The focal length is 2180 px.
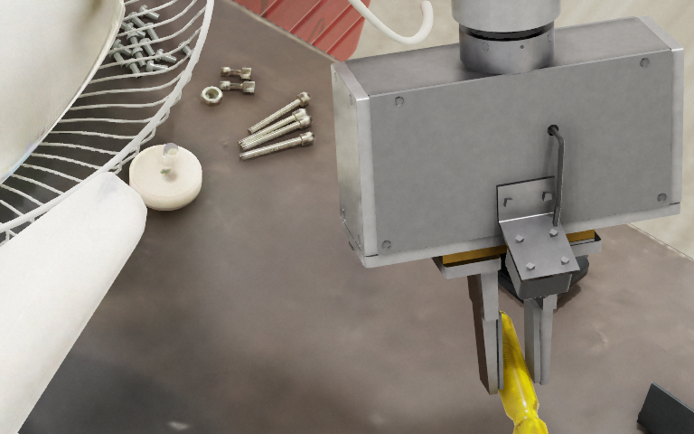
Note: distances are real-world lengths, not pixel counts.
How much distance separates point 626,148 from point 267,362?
0.28 meters

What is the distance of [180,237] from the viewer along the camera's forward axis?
122.2 centimetres

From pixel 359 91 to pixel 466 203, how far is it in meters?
0.07

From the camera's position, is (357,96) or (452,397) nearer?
(357,96)

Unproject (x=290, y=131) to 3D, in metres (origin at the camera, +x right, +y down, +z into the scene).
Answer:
(-0.033, -0.050, 1.275)

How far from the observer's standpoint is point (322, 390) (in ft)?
3.82

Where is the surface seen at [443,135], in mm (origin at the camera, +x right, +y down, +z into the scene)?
(42, -36, 950)

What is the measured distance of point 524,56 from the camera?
945mm

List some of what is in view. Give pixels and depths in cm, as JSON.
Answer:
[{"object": "cream disc", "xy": [180, 184], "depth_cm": 122.9}, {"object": "white wire fan guard", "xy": [147, 129], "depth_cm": 114.9}, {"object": "long screw", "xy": [281, 146], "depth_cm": 126.3}]

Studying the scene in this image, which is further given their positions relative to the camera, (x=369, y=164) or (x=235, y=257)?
(x=235, y=257)

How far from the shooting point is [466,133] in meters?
0.95

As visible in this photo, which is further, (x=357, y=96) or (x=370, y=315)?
(x=370, y=315)

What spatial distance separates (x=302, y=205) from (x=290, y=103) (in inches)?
2.90

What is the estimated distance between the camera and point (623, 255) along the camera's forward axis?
48.60 inches

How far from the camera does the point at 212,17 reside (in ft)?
4.36

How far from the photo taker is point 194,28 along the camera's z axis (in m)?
1.32

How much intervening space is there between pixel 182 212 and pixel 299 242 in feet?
0.23

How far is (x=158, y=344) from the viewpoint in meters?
1.18
